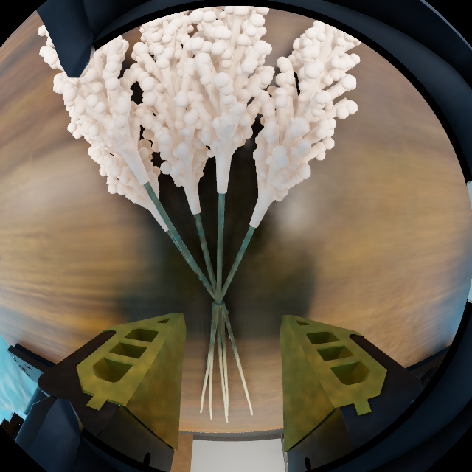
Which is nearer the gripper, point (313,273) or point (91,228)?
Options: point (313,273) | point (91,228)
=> point (313,273)
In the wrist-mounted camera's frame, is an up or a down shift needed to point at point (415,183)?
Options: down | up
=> up
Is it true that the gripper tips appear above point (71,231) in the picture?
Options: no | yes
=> no
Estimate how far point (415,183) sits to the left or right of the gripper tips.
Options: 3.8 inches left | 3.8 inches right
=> 3.8 inches right
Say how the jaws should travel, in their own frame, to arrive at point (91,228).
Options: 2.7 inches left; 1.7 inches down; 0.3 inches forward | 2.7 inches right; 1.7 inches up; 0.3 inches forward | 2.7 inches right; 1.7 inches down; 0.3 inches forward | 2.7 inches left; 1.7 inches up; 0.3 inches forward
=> 2.7 inches left; 1.7 inches up; 0.3 inches forward
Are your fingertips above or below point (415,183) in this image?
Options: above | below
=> below
